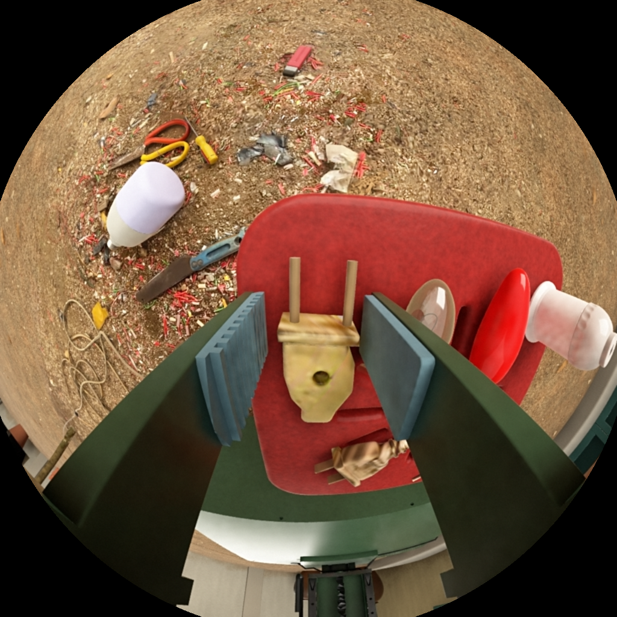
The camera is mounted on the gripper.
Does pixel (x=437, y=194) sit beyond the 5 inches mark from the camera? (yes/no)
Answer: yes
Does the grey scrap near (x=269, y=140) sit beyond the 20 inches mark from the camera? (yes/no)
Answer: no
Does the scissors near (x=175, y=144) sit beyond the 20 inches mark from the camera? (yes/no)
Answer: no
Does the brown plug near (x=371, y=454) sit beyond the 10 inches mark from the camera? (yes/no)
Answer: no
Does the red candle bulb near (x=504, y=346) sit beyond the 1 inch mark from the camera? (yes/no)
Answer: yes
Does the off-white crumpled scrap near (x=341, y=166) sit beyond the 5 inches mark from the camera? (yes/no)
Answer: yes
